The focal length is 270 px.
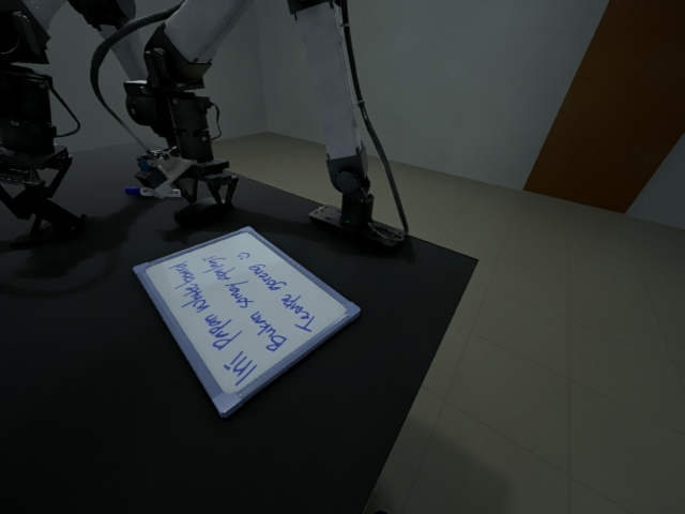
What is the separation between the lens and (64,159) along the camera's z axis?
472 mm

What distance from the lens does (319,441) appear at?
252mm

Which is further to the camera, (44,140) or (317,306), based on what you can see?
(44,140)

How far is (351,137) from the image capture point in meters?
0.444

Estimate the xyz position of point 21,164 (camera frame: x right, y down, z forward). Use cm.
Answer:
(-46.8, -13.5, 39.9)

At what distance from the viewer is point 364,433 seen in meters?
0.260

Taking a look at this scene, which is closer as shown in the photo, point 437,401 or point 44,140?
point 44,140

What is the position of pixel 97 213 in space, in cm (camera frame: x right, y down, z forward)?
(-50.8, -9.0, 56.7)

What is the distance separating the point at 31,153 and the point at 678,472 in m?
1.844

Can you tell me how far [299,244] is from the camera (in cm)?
51.2

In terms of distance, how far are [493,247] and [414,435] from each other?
147.3cm

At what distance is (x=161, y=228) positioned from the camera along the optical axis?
1.749 feet

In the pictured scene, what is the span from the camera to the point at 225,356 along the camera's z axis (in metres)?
0.309

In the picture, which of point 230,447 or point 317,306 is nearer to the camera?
point 230,447

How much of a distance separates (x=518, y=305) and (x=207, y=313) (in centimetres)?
160.5

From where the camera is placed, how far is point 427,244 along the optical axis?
535mm

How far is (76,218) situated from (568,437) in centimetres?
154.4

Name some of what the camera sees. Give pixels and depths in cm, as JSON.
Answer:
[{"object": "small white whiteboard", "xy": [263, 311], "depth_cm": 36.6}, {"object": "black eraser", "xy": [208, 207], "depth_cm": 56.2}]
